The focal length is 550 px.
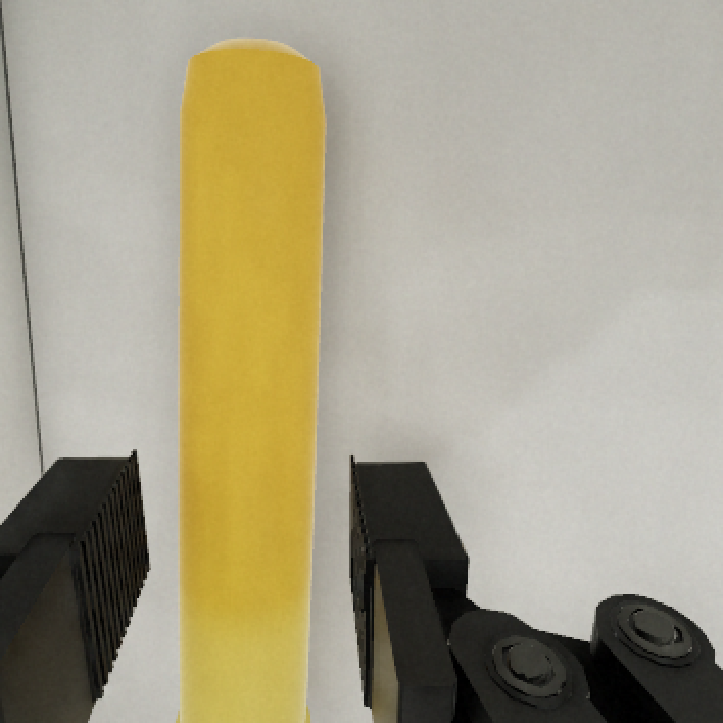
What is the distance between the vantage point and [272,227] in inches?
2.39

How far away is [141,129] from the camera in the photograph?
0.276 ft

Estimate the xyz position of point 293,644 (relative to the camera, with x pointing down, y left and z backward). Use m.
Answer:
(0.038, 0.010, -0.077)

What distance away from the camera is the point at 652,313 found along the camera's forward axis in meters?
0.064

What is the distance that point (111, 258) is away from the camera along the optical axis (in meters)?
0.093

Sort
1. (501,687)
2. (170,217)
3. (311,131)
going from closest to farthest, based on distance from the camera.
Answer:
(501,687) < (311,131) < (170,217)

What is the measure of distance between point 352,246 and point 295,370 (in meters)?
0.020

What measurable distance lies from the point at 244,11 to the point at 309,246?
38mm

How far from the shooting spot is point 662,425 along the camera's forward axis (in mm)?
66

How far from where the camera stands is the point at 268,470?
0.223ft

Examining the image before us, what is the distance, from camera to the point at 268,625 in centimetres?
7.4

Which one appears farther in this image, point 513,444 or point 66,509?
point 513,444

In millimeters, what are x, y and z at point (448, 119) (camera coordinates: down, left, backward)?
(-30, -10, -67)

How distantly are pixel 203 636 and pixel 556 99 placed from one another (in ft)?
0.258

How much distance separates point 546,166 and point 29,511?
0.216 feet

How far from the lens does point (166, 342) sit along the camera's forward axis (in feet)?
0.302

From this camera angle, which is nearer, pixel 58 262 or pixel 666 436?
pixel 666 436
